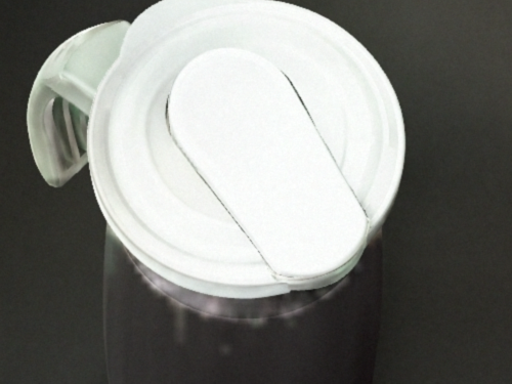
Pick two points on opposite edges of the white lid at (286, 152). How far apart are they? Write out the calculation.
Real span ≈ 8.7 cm
Edge pixels: (88, 130), (403, 166)
Apparent span = √((403 − 88)² + (166 − 130)²) = 317 px
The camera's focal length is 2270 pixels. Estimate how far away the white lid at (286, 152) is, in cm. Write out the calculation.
Distance = focal length × real span / apparent span = 2270 × 8.7 / 317 = 62.3 cm
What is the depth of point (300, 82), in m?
0.627
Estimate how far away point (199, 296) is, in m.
0.634
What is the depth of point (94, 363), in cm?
84.1
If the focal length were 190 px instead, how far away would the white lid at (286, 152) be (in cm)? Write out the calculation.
Distance = focal length × real span / apparent span = 190 × 8.7 / 317 = 5.2 cm
